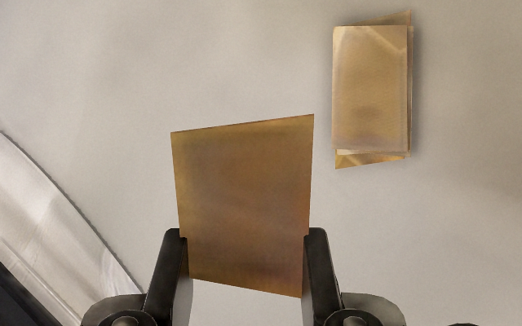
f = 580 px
**Question:** Confirm or deny: the tan rectangular card at <236, 179> is wider than 2.5in.
**Answer:** No

